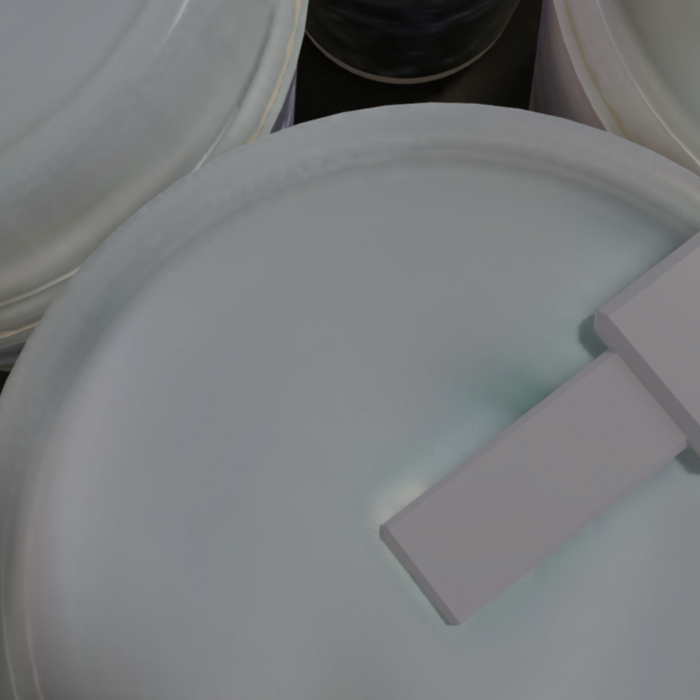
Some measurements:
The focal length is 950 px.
### Is point [605, 294] more than 43 millimetres from where the picture was taken?
a: Yes
b: No
a

### What distance is point [314, 685] from the camera at?
a: 153 millimetres
b: 76 millimetres
c: 53 millimetres
d: 108 millimetres
b

### Is the separation between point [265, 345] and the camera under 40 millimetres?
a: No
b: Yes
a

### Depth estimate for point [296, 472], please.
a: 79 millimetres
b: 21 millimetres
c: 40 millimetres
a

### How far away does point [120, 182] sit from the point where this was shot?
a: 90 millimetres
b: 146 millimetres
a

### Estimate how far point [120, 182] lies from point [439, 488] in the physical scene.
a: 75 millimetres
b: 42 millimetres
b

